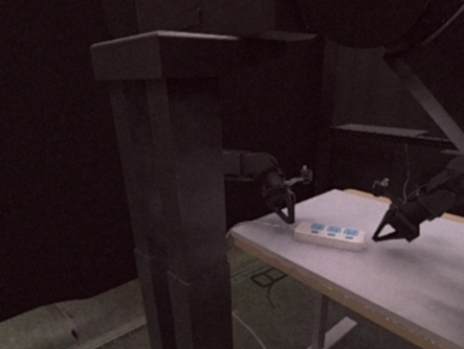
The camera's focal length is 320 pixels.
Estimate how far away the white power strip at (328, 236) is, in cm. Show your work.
Physical span ~ 18.4 cm
Endpoints: (291, 230), (363, 242)
Apparent span = sqrt((363 - 291)**2 + (242 - 230)**2) = 73 px
Distance from the camera = focal length * physical span / apparent span = 320 * 18.4 / 73 = 80.7 cm
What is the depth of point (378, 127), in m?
2.348
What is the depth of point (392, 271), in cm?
69.8
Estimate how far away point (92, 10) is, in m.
1.139
